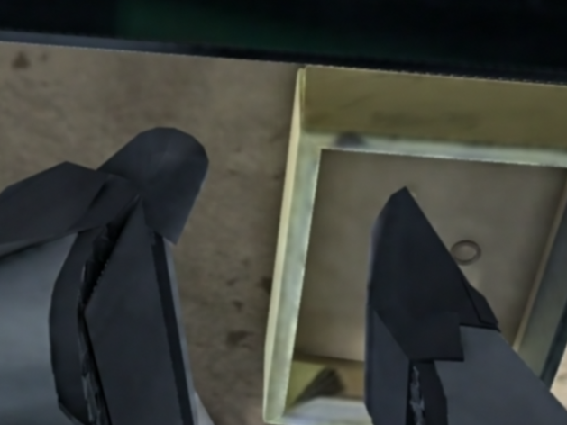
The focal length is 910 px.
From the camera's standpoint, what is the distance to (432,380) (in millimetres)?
102

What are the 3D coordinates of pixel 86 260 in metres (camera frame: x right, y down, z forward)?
(-0.019, 0.005, 0.089)

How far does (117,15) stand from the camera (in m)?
0.151

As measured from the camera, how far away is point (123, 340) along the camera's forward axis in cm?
9.7

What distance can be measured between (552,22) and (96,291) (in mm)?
103

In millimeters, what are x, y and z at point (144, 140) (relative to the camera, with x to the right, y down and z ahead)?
(-15, -8, 98)

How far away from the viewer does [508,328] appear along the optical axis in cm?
29.5

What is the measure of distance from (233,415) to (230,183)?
104 millimetres

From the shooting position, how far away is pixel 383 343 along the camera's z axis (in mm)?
110

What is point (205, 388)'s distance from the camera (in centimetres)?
33.1

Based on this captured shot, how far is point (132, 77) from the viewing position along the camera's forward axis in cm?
25.4

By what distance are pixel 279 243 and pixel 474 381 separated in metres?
0.172

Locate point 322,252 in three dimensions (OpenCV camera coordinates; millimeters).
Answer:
(12, 12, 280)

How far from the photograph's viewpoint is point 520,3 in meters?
0.162

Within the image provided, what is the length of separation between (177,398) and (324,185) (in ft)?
0.498

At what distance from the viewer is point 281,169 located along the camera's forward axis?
0.270m
